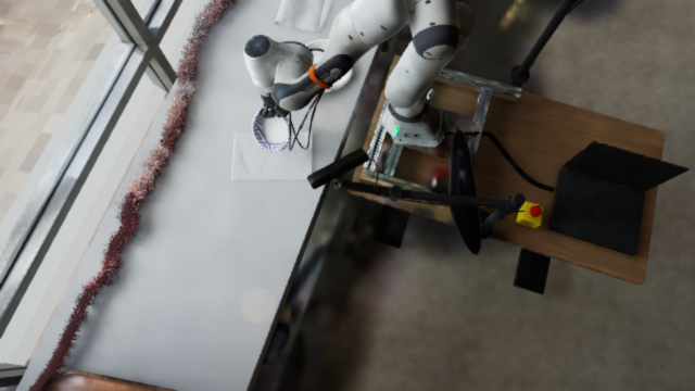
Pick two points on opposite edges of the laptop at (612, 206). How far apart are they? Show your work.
True size: about 34.1 cm
Opposite edges: (600, 246), (630, 151)
Apparent size = sqrt((630 - 600)^2 + (246 - 151)^2) = 100 px
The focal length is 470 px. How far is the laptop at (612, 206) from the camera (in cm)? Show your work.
Depth = focal length * true size / apparent size = 470 * 34.1 / 100 = 160.3 cm
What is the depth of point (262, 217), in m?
1.58
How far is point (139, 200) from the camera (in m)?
1.57
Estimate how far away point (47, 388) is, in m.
1.40
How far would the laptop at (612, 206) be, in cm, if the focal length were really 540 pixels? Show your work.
Depth = focal length * true size / apparent size = 540 * 34.1 / 100 = 184.1 cm
